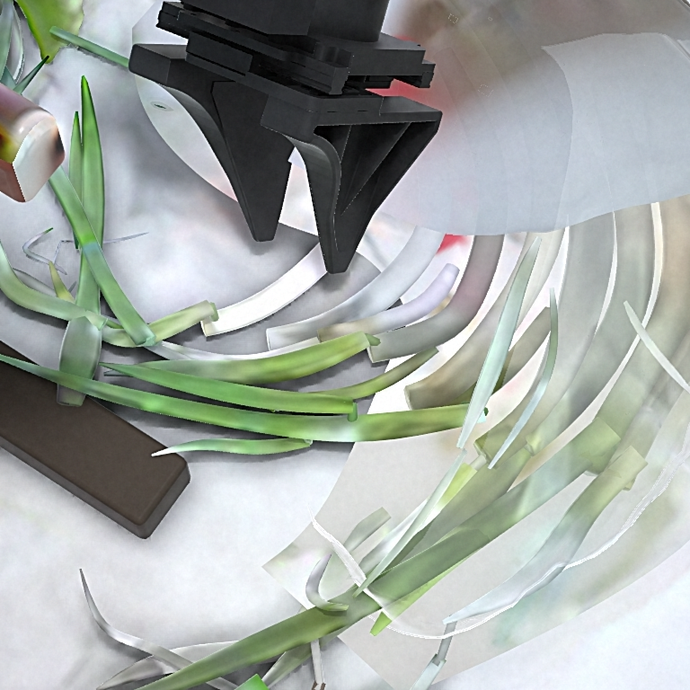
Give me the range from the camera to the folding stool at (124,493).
751 millimeters
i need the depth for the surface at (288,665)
737 millimeters
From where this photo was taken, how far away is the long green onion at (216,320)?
792 millimeters
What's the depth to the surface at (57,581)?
763 millimeters
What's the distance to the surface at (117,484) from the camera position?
752 millimeters
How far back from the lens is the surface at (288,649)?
707 millimeters
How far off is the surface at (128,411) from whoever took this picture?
791 millimeters
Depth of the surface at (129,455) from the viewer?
757 millimeters
